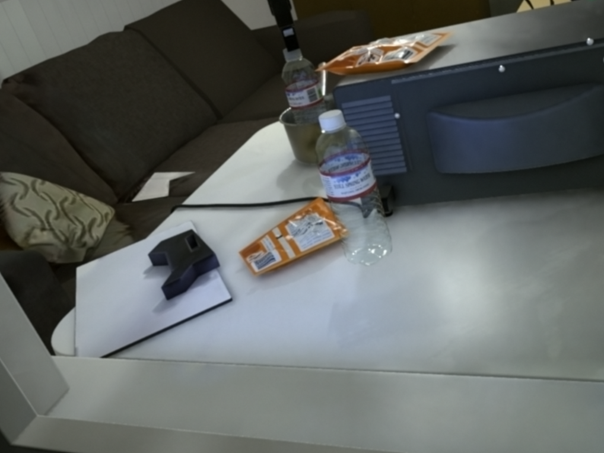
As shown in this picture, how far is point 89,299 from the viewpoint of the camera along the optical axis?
898 millimetres

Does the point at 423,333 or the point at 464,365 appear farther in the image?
the point at 423,333

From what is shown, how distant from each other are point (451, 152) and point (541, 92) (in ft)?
0.412

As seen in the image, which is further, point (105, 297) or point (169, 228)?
point (169, 228)

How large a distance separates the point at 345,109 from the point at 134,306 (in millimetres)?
386

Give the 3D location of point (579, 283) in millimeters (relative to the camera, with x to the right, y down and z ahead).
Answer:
(290, 59, 628)

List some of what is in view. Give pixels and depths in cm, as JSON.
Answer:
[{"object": "water bottle", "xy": [362, 200], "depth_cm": 72.9}, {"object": "black bracket", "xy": [198, 259], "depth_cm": 86.1}, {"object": "orange snack bag", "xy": [287, 234], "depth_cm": 86.5}]

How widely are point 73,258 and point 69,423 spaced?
51.19 inches

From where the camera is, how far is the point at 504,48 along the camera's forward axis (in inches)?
28.18

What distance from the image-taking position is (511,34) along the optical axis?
2.486ft

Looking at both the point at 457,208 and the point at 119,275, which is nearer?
the point at 457,208

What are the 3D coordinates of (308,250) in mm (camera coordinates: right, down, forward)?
(9, 32, 821)

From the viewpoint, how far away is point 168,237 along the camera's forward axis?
1011mm

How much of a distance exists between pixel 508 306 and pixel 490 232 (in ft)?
0.502

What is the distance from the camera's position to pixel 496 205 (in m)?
0.815

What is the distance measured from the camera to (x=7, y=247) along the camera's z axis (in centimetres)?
180.1

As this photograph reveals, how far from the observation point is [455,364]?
579 mm

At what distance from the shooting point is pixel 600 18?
2.340 ft
